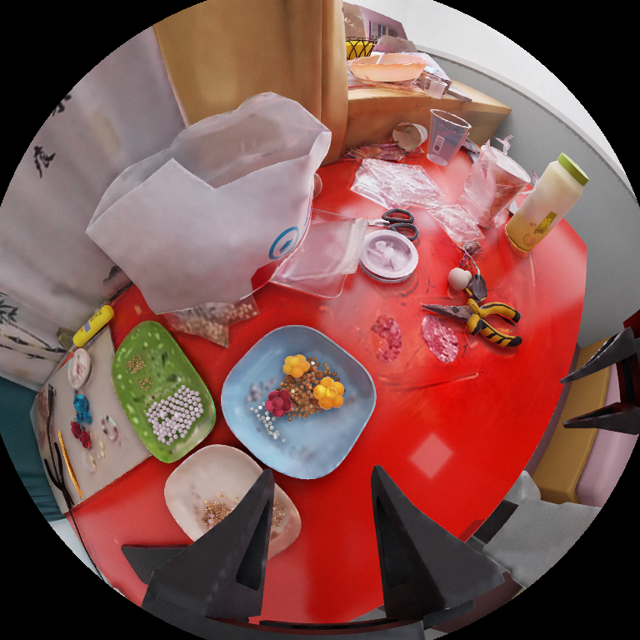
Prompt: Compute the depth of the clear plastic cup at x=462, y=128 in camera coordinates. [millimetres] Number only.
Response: 289

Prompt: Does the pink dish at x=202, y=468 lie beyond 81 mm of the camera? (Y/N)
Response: Y

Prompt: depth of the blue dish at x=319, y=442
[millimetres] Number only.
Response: 213

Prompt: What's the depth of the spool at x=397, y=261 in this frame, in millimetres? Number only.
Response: 289

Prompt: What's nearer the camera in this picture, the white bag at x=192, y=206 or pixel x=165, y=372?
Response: white bag at x=192, y=206

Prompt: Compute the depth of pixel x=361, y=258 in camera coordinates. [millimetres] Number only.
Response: 276

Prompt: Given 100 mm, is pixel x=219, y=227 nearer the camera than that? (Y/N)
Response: N

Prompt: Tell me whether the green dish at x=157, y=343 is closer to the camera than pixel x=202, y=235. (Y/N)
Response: N

